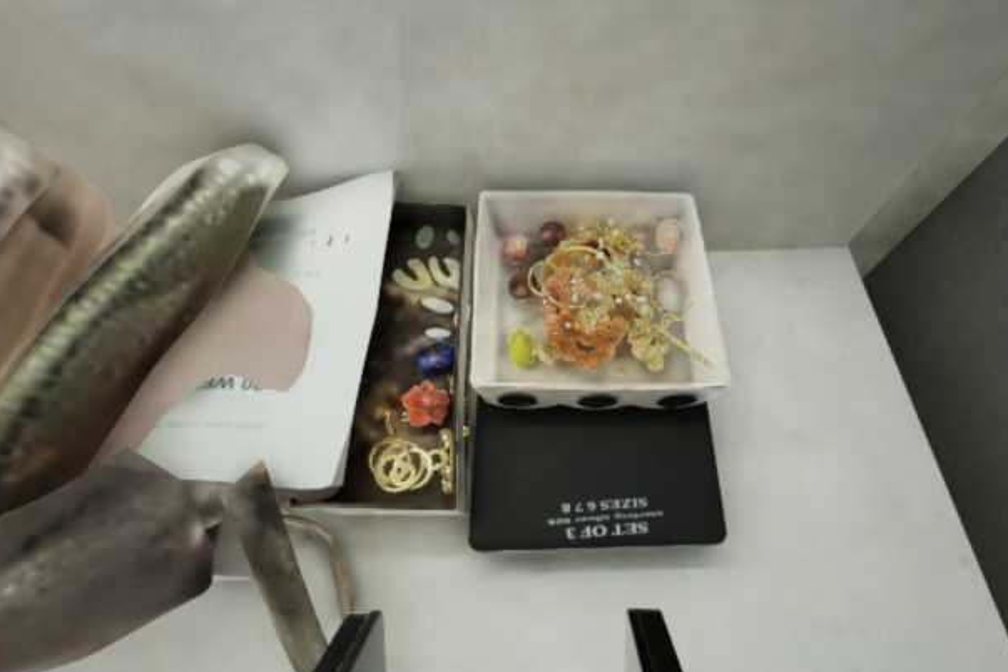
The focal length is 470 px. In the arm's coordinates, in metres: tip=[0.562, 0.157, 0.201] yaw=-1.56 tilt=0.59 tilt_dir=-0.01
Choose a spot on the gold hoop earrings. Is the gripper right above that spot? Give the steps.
Gold hoop earrings: at (381, 482)
Where the gripper would land: (523, 611)
Error right in the image ≈ -0.059 m
Error up in the image ≈ 0.051 m
Image right, in the arm's axes = (cos(yaw), sin(yaw)) = (cos(-1.56), sin(-1.56)) = (0.011, -1.000)
Image up, in the arm's axes = (-sin(yaw), cos(yaw)) = (1.000, 0.011)
Move = error right * image right + error up * image up = -0.059 * (0.011, -1.000) + 0.051 * (1.000, 0.011) = (0.050, 0.060) m
Target = tip + move = (0.562, 0.157) + (0.050, 0.060) = (0.612, 0.217) m
Distance to move = sqrt(0.050^2 + 0.060^2) = 0.078 m
Lined up (within 0.02 m)? 0.078 >= 0.02, so no
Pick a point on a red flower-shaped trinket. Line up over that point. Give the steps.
Red flower-shaped trinket: at (422, 398)
Where the gripper would land: (523, 611)
Error right in the image ≈ -0.044 m
Error up in the image ≈ 0.084 m
Image right, in the arm's axes = (cos(yaw), sin(yaw)) = (cos(-1.56), sin(-1.56)) = (0.011, -1.000)
Image up, in the arm's axes = (-sin(yaw), cos(yaw)) = (1.000, 0.011)
Move = error right * image right + error up * image up = -0.044 * (0.011, -1.000) + 0.084 * (1.000, 0.011) = (0.084, 0.045) m
Target = tip + move = (0.562, 0.157) + (0.084, 0.045) = (0.646, 0.202) m
Distance to move = sqrt(0.084^2 + 0.045^2) = 0.095 m
Lined up before the move (within 0.02 m)? 0.095 >= 0.02, so no
